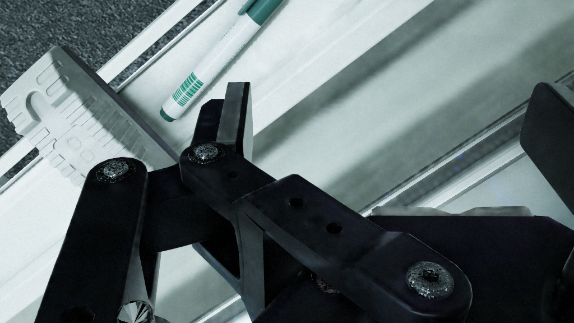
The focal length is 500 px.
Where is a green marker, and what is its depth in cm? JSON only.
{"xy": [183, 91], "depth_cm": 39.6}
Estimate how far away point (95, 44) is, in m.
1.040
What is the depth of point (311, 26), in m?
0.398
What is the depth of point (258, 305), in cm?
10.0
